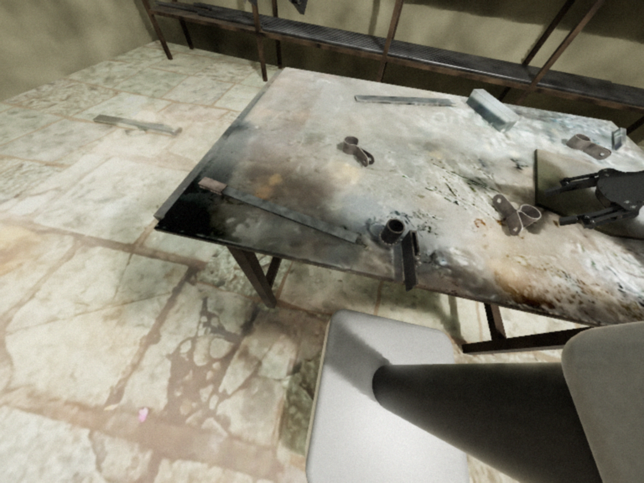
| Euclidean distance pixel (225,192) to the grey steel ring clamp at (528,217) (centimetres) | 58 |
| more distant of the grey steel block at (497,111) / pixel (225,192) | grey steel block at (497,111) |
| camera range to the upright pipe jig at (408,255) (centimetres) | 32 |
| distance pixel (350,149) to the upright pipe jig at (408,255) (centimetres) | 29 |
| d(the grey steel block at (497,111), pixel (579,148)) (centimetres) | 24 |
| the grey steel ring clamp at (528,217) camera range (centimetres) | 38 |
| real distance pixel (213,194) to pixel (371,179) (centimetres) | 33 |
